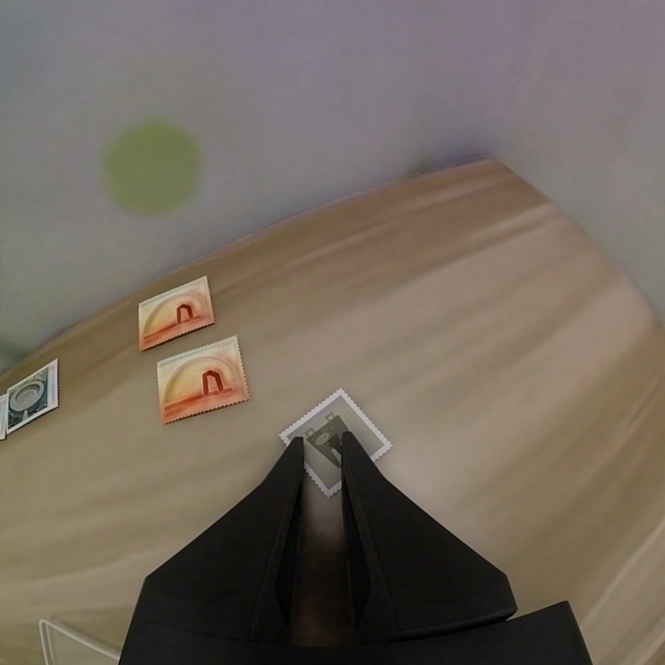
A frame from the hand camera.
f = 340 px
In this image, the depth of the grey arena stamp near (x=30, y=402) is roughly 13.0 cm.
Pixel (x=53, y=351) appears at a camera distance of 14.8 cm.
Comparing how far pixel (x=489, y=439) and pixel (x=360, y=576) are from the camera, the nearer is pixel (x=360, y=576).
The distance from the camera to pixel (x=429, y=203) comes out to 17.9 cm.
From the lens, pixel (x=530, y=574) is about 8.5 cm away.
Pixel (x=151, y=523) appears at a camera distance of 10.4 cm.
